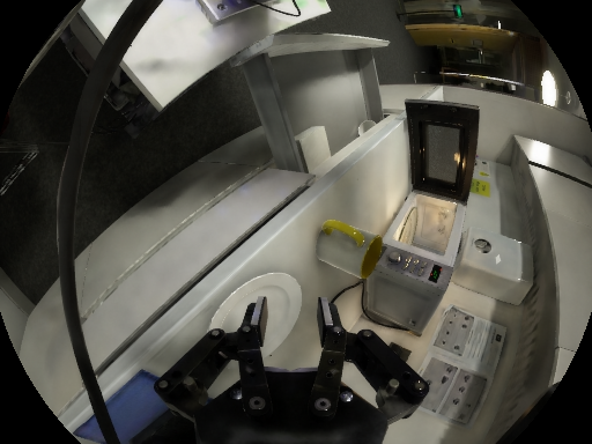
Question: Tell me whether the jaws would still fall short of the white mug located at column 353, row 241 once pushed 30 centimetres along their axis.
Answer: No

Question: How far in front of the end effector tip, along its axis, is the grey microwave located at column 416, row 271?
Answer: 28.3 centimetres

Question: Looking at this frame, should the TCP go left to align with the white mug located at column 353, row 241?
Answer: No

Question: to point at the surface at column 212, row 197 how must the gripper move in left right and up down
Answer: Left 20.1 centimetres, up 5.3 centimetres

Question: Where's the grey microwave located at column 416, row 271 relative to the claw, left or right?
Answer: Right

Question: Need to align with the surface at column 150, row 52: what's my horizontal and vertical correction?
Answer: Left 22.1 centimetres, up 31.3 centimetres

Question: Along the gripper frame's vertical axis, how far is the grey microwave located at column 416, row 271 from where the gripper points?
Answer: Down 12.3 centimetres

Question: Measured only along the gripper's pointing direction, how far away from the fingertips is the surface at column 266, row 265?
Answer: 13.8 centimetres

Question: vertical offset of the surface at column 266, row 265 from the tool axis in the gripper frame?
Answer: Down 2.7 centimetres

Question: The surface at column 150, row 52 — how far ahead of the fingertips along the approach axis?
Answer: 10.7 centimetres

